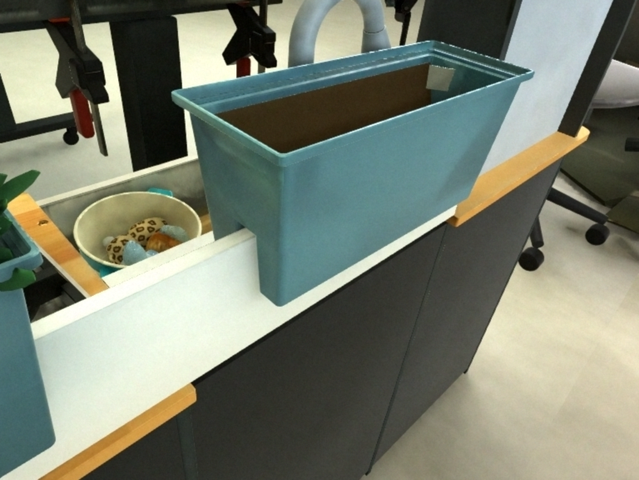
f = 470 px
(1) From where the camera stands, is the spot at pixel x=259, y=22 or the spot at pixel x=615, y=452 closer? Return JSON.
Solution: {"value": "spot at pixel x=259, y=22"}
(2) What's the length of the vector from the spot at pixel x=435, y=44 to the spot at pixel x=139, y=369? [metres] Roughly is fine. Return JSON.
Solution: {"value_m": 0.36}
(3) Does the spot at pixel x=435, y=44 fall at a range of less than 0.9 m from the camera? Return JSON.
Solution: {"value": true}
(4) Is the spot at pixel x=611, y=55 less than 0.83 m from the camera? Return JSON.
Solution: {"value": true}
